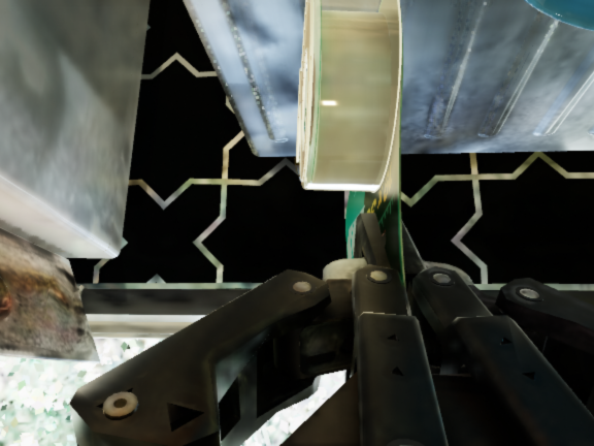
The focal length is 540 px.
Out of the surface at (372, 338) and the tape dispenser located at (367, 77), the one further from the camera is the tape dispenser located at (367, 77).
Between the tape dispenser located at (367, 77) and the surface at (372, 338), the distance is 74 mm.
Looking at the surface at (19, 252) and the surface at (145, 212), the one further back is the surface at (145, 212).
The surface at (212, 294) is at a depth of 446 mm.
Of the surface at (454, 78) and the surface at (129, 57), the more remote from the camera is the surface at (129, 57).
